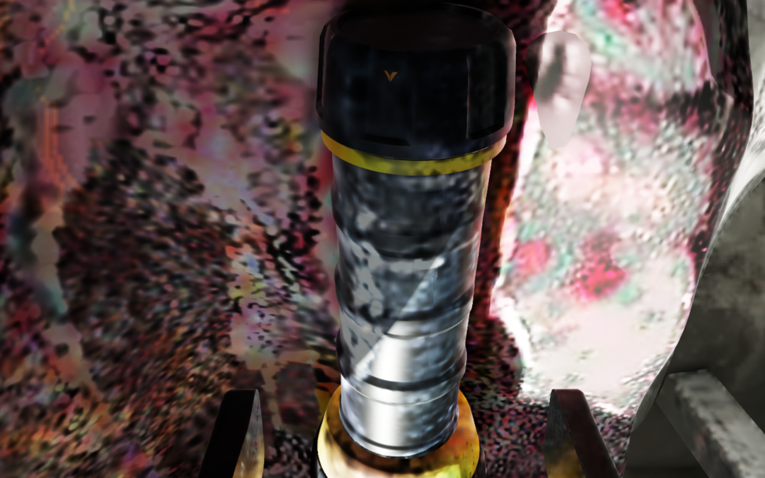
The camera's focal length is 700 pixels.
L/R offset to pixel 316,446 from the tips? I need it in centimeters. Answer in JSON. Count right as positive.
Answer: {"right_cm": -2.9}
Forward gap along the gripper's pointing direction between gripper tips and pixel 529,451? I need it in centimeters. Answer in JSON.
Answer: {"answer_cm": 10.3}
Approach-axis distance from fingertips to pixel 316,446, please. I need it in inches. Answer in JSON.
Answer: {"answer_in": 2.7}
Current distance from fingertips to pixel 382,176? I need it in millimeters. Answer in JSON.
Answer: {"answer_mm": 55}
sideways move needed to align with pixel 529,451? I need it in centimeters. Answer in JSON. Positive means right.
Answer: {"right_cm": 5.9}
